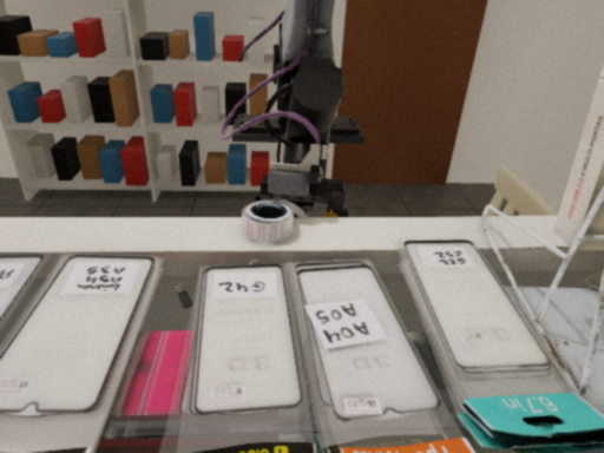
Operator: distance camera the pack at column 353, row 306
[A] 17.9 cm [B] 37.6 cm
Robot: [B]
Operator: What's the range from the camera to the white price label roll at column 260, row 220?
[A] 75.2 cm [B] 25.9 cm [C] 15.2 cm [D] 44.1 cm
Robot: [D]
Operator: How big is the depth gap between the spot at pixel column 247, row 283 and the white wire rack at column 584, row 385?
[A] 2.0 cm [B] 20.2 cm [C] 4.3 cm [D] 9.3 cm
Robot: [D]
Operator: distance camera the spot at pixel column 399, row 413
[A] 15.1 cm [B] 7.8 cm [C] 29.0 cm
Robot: [C]
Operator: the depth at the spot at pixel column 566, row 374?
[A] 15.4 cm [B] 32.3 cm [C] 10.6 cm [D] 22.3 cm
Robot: [B]
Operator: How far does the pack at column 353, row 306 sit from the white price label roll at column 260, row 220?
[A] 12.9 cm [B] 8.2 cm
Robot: [A]
